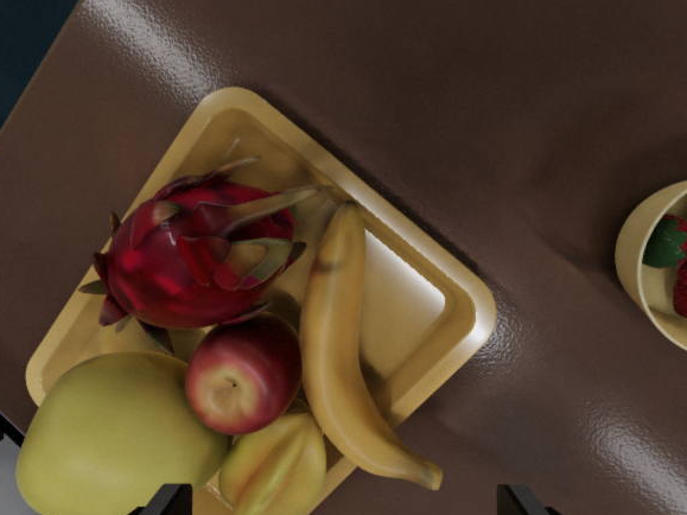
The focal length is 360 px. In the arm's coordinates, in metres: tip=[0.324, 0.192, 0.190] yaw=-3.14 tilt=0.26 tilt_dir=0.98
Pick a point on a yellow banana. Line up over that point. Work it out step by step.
Yellow banana: pixel (326, 341)
Spot straight below the gripper: (378, 296)
Offset right in the image: about -0.033 m
Offset up in the image: about -0.018 m
Image right, in the arm's axes = (cos(yaw), sin(yaw)) = (cos(-3.14), sin(-3.14)) = (-1.000, -0.002)
Image up, in the arm's axes = (-sin(yaw), cos(yaw)) = (0.002, -1.000)
Move = offset right * image right + offset up * image up = -0.033 * (-1.000, -0.002) + (-0.018) * (0.002, -1.000) = (0.033, 0.018) m
Target = tip + move = (0.324, 0.192) + (0.033, 0.018) = (0.357, 0.210) m
Length of the move = sqrt(0.033^2 + 0.018^2) = 0.038 m
Already lined up (within 0.02 m)? 0.038 >= 0.02, so no
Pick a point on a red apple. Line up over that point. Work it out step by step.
Red apple: pixel (245, 375)
Spot straight below the gripper: (378, 296)
Offset right in the image: about -0.081 m
Offset up in the image: about -0.032 m
Image right, in the arm's axes = (cos(yaw), sin(yaw)) = (cos(-3.14), sin(-3.14)) = (-1.000, -0.002)
Image up, in the arm's axes = (-sin(yaw), cos(yaw)) = (0.002, -1.000)
Move = offset right * image right + offset up * image up = -0.081 * (-1.000, -0.002) + (-0.032) * (0.002, -1.000) = (0.081, 0.032) m
Target = tip + move = (0.324, 0.192) + (0.081, 0.032) = (0.405, 0.224) m
Length of the move = sqrt(0.081^2 + 0.032^2) = 0.087 m
Already lined up (within 0.02 m)? 0.087 >= 0.02, so no
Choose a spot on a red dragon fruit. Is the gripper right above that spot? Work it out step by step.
Red dragon fruit: pixel (164, 262)
Spot straight below the gripper: (378, 296)
Offset right in the image: about -0.113 m
Offset up in the image: about 0.047 m
Image right, in the arm's axes = (cos(yaw), sin(yaw)) = (cos(-3.14), sin(-3.14)) = (-1.000, -0.002)
Image up, in the arm's axes = (-sin(yaw), cos(yaw)) = (0.002, -1.000)
Move = offset right * image right + offset up * image up = -0.113 * (-1.000, -0.002) + 0.047 * (0.002, -1.000) = (0.113, -0.047) m
Target = tip + move = (0.324, 0.192) + (0.113, -0.047) = (0.437, 0.145) m
Length of the move = sqrt(0.113^2 + (-0.047)^2) = 0.122 m
Lined up (within 0.02 m)? 0.122 >= 0.02, so no
